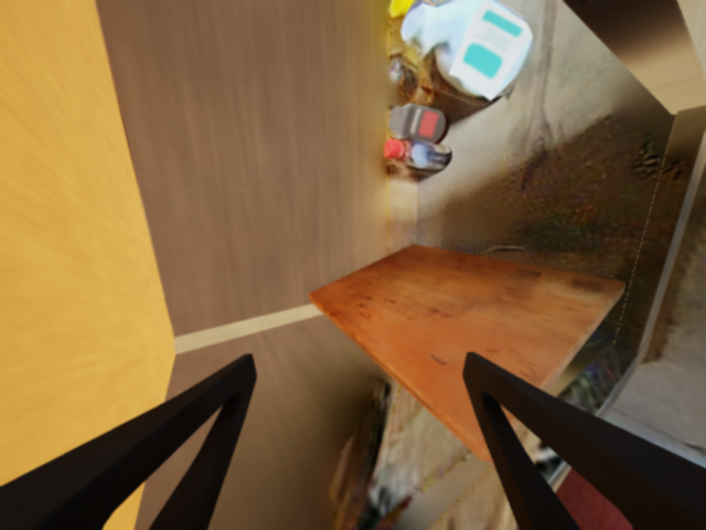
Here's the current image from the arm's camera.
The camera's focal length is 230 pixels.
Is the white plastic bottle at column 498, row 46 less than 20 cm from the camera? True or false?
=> false
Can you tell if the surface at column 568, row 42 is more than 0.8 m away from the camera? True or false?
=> false
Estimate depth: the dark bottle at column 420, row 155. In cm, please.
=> 50.1 cm
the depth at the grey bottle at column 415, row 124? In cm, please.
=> 48.5 cm
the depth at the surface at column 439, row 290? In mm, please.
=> 408 mm
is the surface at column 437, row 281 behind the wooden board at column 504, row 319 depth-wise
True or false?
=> true
